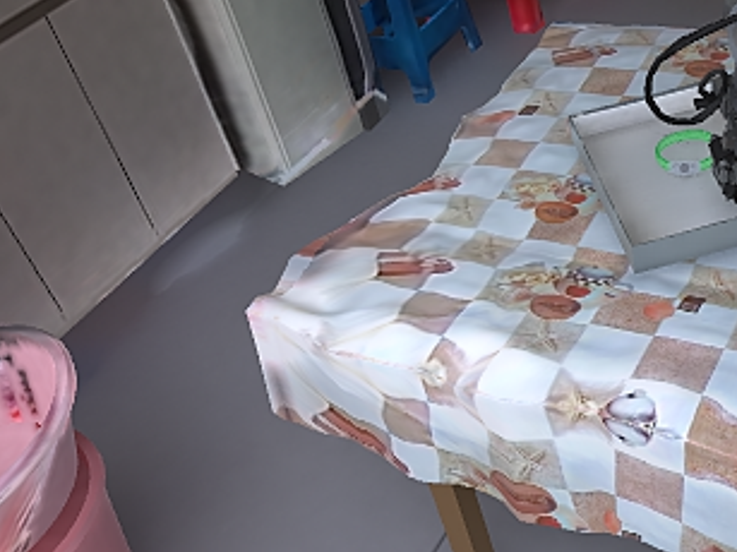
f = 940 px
Based on this photo, what's the distance between the spot at column 550, row 378 and the spot at column 651, row 6?
Options: 2.05 m | 1.22 m
Answer:
2.05 m
Does the spot at column 87, row 236 fall at a range of less than 4 m from the camera?
Options: Yes | No
Answer:
Yes
Which of the spot at column 550, row 378 and the spot at column 250, row 270 is the camera farther from?
Options: the spot at column 550, row 378 | the spot at column 250, row 270
Answer:
the spot at column 250, row 270
The spot at column 481, row 20 nearer to the lens than the spot at column 416, row 493?
Options: Yes | No
Answer:
No
If I'm looking through this camera, how far away is the spot at column 651, row 6?
Options: 2.63 m | 1.81 m
Answer:
2.63 m
How far would I have to move to get from the spot at column 128, row 481 to the spot at column 416, row 493 in a straight line?
Options: 0.54 m | 1.93 m | 1.02 m
Answer:
0.54 m
Distance of the spot at column 481, row 20 relative to the spot at column 250, row 270?
Options: 4.08 m | 2.23 m | 1.21 m
Answer:
1.21 m
